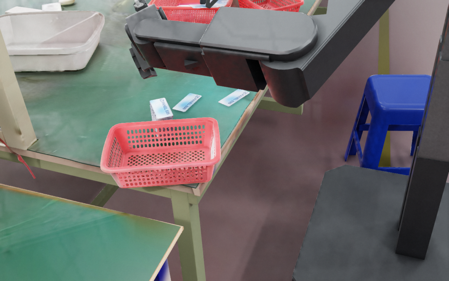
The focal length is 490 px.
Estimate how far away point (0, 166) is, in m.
2.26
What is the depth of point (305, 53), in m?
0.66
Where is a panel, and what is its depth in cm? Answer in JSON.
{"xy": [184, 104], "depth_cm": 119.7}
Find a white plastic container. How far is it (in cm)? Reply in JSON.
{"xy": [62, 50], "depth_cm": 130.1}
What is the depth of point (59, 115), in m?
1.19
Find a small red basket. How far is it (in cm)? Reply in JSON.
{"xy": [213, 141], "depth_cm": 99.3}
